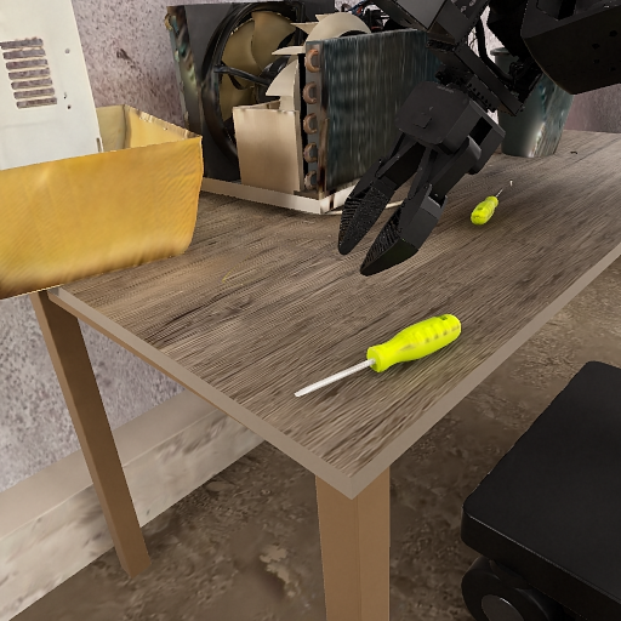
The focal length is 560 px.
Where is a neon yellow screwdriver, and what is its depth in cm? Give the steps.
Location: (446, 326)
Edges: (371, 347), (383, 370)
Apparent span = √((383 - 371)² + (370 - 347)²) = 26 px
True span ≈ 2.2 cm
Distance = focal length · true span / apparent span = 560 · 2.2 / 26 = 47.4 cm
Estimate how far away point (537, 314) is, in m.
0.538
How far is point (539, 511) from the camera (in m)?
0.902
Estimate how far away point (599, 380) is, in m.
1.198
